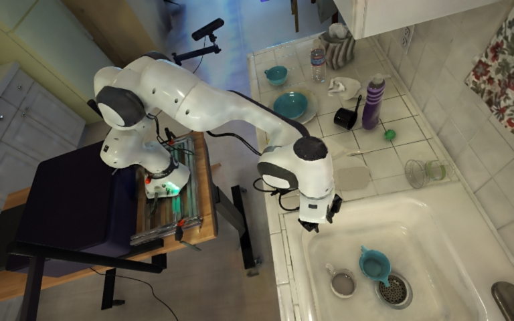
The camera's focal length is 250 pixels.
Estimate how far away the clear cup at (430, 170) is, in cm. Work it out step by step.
Physical size ~ 7.2 cm
Endpoints: (430, 160), (430, 183)
Size in pixels = 183 - 160 = 23 px
Depth = focal length * physical size / size in pixels = 250 * 7.2 / 23 = 78.3 cm
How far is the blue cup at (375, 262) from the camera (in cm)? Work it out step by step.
Physical size ~ 9.6 cm
Endpoints: (368, 278), (381, 252)
Size in pixels = sqrt((381 - 368)**2 + (278 - 252)**2) = 29 px
Depth = focal length * physical size / size in pixels = 250 * 9.6 / 29 = 82.8 cm
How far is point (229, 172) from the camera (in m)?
2.137
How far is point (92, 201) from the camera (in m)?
1.007
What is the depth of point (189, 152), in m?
1.246
